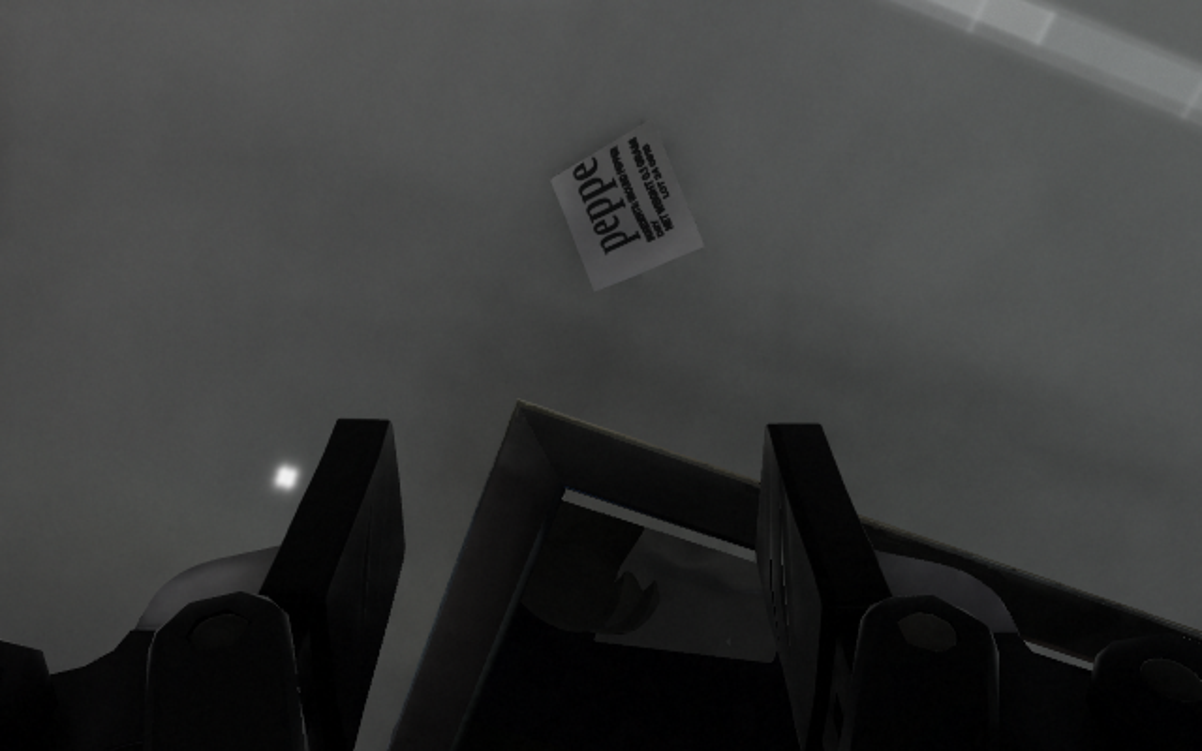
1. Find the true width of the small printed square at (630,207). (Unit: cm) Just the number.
2.5
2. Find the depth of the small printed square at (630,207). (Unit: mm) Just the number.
217
